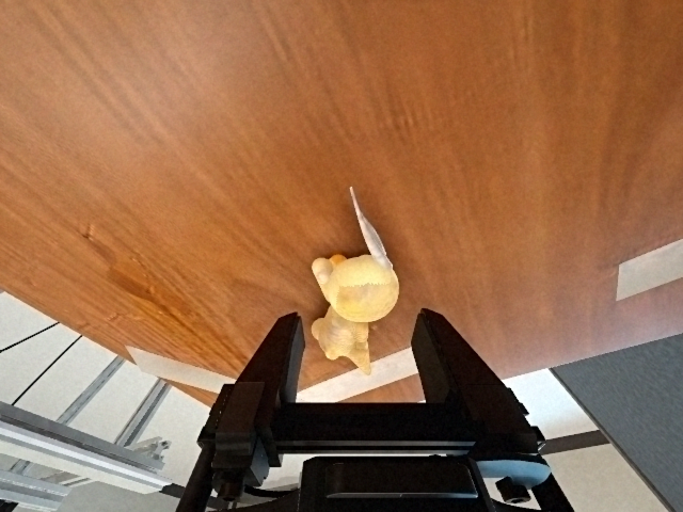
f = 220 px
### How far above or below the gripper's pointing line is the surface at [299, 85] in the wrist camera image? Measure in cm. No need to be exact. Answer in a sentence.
Go 9 cm up.

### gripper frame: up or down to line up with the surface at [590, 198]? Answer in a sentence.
It's up.

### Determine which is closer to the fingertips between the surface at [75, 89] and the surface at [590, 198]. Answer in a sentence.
The surface at [590, 198], it's closer.

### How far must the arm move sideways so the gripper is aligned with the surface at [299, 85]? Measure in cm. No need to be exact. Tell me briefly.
About 2 cm to the left, I think.

